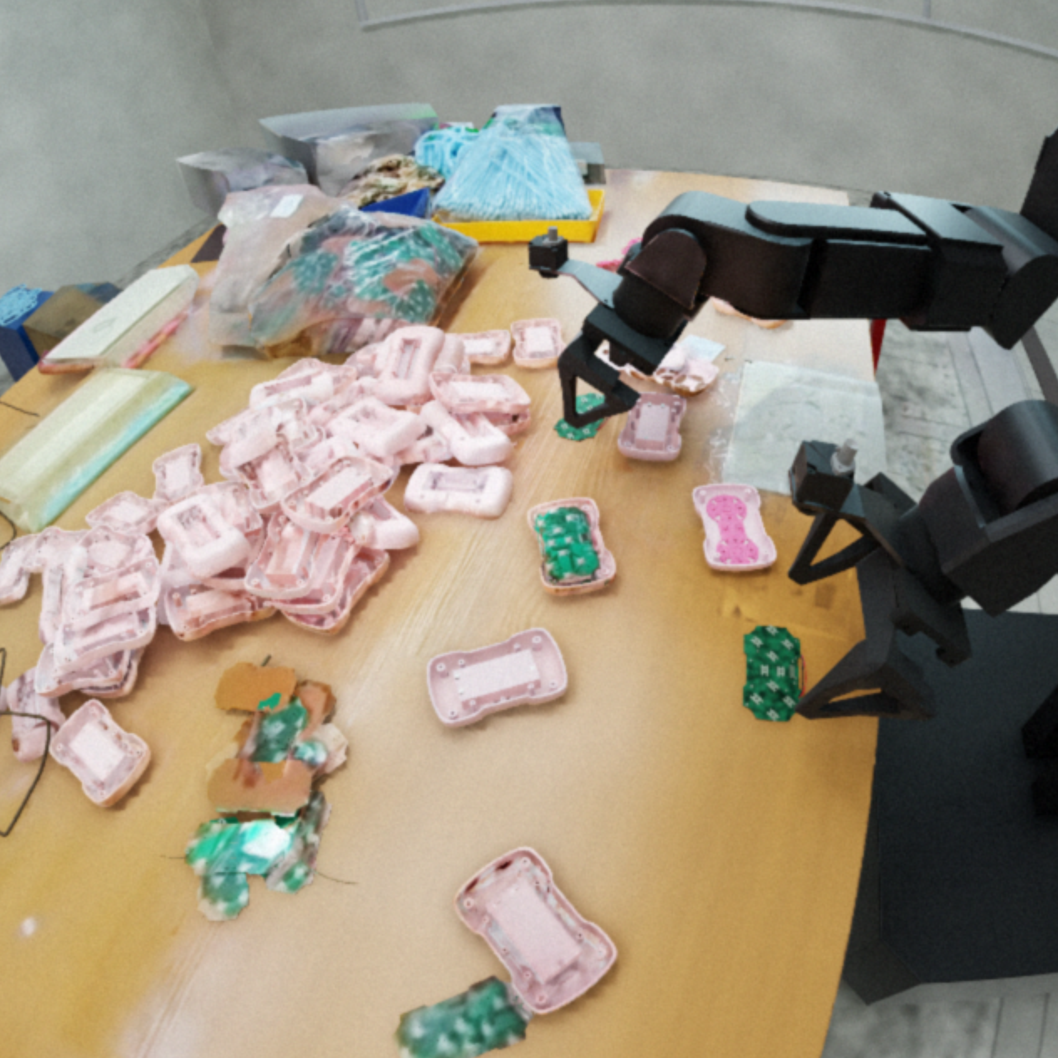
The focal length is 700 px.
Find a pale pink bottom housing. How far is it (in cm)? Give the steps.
Position in the image: (538, 655)
Opposite edges: (430, 696), (562, 658)
Size in pixels = sqrt((562 - 430)^2 + (696 - 658)^2) = 137 px
True size: about 8.9 cm
Distance = focal length * true size / size in pixels = 700 * 8.9 / 137 = 45.5 cm
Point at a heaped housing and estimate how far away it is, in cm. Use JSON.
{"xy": [114, 630], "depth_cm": 49.2}
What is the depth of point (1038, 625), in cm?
92.3
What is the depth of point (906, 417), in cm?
167.9
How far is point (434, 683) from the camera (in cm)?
46.1
